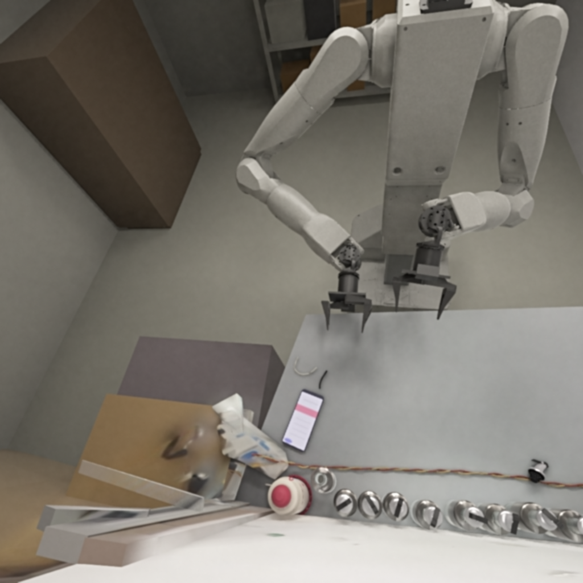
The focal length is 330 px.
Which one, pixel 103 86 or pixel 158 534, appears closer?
pixel 158 534

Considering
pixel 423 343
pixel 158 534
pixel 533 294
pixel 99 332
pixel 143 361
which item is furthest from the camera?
pixel 99 332

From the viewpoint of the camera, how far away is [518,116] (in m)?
0.856

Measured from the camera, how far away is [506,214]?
895 millimetres

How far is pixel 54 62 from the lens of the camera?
1.570 m

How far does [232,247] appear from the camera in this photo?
92.05 inches

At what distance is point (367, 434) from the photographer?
0.900 meters

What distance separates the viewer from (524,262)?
189.3cm

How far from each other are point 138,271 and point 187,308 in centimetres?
54.8

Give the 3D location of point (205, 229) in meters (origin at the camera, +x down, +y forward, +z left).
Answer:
(-0.457, 2.477, 0.634)

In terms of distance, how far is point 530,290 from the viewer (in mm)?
1803

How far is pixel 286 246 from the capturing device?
2.257 metres

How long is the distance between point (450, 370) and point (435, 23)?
0.832 m

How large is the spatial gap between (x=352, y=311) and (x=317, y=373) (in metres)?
0.214

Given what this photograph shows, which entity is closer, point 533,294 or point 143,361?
point 143,361

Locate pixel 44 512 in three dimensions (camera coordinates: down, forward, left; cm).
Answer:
(28.3, 42.9, 31.7)

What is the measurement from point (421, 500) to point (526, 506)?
20.3cm
